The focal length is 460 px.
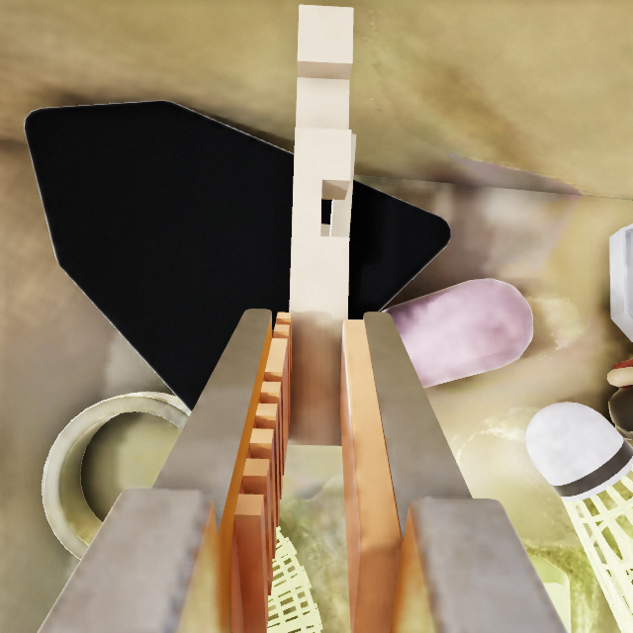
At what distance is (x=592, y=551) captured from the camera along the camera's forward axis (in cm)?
13.4

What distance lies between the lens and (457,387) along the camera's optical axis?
156 millimetres

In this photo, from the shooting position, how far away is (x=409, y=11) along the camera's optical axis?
0.086 m

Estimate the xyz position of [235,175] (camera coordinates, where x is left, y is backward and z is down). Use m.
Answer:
(0.021, -0.120, -0.037)

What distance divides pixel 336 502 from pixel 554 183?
130 mm

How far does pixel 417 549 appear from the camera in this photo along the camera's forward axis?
29mm

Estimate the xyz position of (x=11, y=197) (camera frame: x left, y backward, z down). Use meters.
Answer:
(0.101, -0.153, -0.040)

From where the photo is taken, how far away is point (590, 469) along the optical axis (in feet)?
0.427

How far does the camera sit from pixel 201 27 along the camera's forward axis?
0.094 meters

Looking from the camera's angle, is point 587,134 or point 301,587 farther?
point 301,587

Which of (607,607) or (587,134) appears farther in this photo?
(607,607)

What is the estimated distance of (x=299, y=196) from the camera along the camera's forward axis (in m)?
0.074

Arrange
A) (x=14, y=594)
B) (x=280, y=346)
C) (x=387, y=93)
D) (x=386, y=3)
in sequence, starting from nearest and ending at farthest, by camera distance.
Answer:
(x=280, y=346)
(x=386, y=3)
(x=387, y=93)
(x=14, y=594)

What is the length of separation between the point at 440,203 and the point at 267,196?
7.2 centimetres

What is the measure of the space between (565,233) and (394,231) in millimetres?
82

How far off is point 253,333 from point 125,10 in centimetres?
7.5

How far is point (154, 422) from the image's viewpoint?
14.9 centimetres
